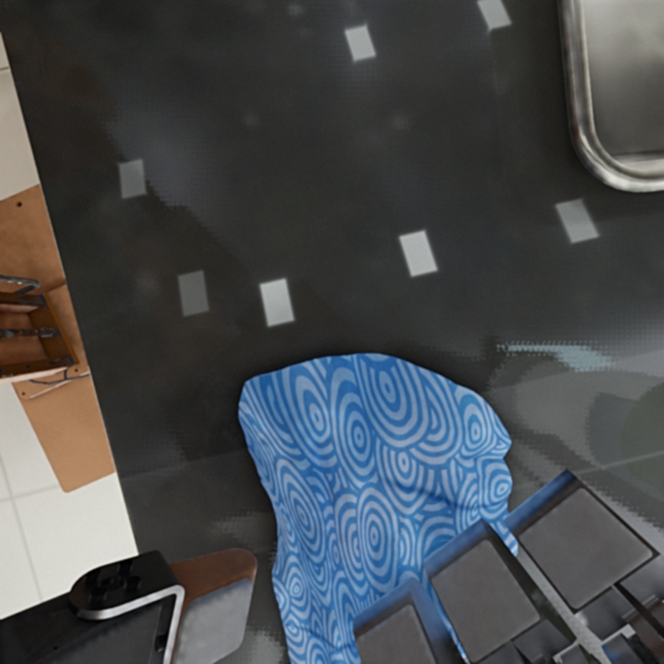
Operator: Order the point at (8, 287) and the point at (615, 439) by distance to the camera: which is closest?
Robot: The point at (615, 439).
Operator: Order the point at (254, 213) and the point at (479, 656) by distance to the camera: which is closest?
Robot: The point at (479, 656).
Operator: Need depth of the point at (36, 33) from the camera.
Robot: 150 millimeters.
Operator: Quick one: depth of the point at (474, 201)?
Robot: 156 millimeters.
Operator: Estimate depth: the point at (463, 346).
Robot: 158 millimeters.
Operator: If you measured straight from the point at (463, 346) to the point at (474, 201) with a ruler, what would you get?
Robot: 72 millimeters.
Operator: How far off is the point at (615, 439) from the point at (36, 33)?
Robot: 344 millimeters.
